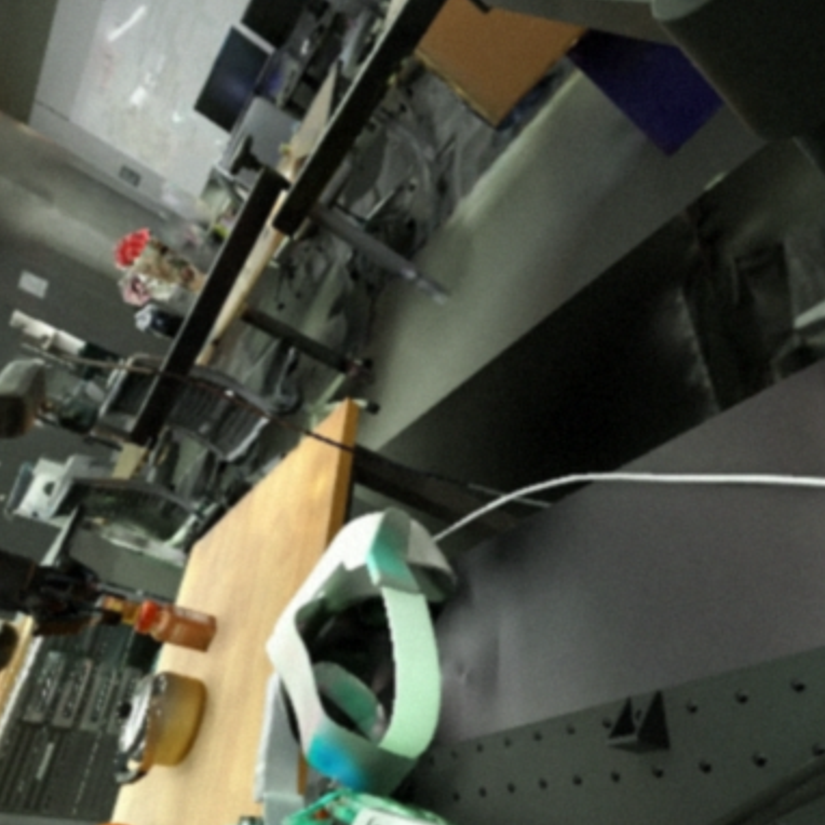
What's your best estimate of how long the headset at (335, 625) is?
195 millimetres

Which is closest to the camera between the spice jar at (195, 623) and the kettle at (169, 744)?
The kettle

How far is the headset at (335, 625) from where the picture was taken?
488 millimetres

